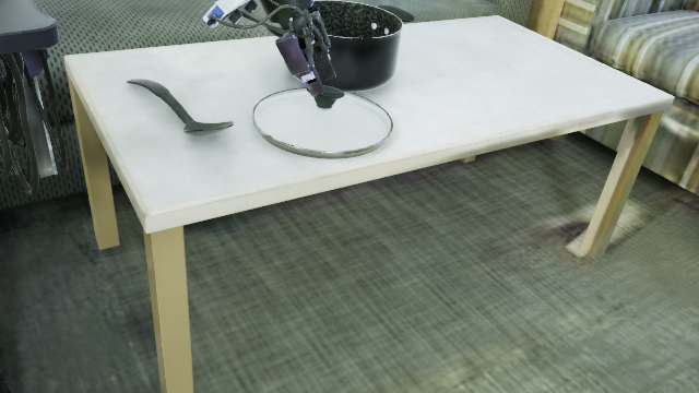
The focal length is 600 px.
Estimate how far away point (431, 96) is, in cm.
114.6
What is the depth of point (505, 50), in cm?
141.4
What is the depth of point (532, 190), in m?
1.754
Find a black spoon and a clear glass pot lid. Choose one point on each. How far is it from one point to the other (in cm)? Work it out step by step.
Black spoon: at (165, 95), depth ≈ 97.4 cm
Clear glass pot lid: at (311, 135), depth ≈ 91.3 cm
Offset in the image plane ≈ 25.3 cm
Depth offset = 97.4 - 91.3 = 6.1 cm
Distance = √(offset in the image plane² + depth offset²) = √(25.3² + 6.1²) = 26.0 cm
